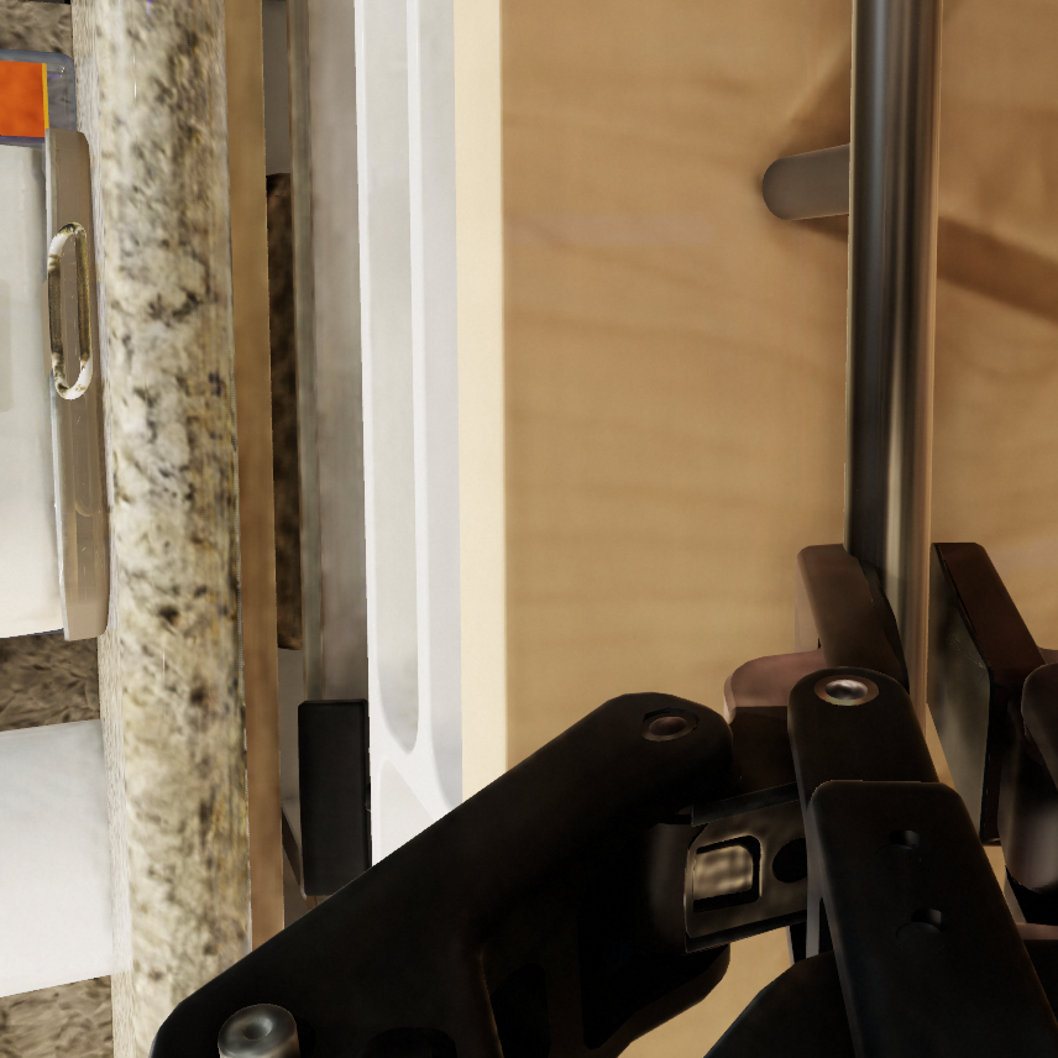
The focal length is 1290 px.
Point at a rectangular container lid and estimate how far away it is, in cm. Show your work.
Location: (71, 244)
Endpoints: (60, 128), (85, 638)
Size in pixels = sqrt((85 - 60)**2 + (638 - 128)**2) = 511 px
True size ~ 19.2 cm
Distance = focal length * true size / size in pixels = 1290 * 19.2 / 511 = 48.5 cm
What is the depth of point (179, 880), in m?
0.408
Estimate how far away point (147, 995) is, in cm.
41.2
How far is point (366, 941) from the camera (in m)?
0.092
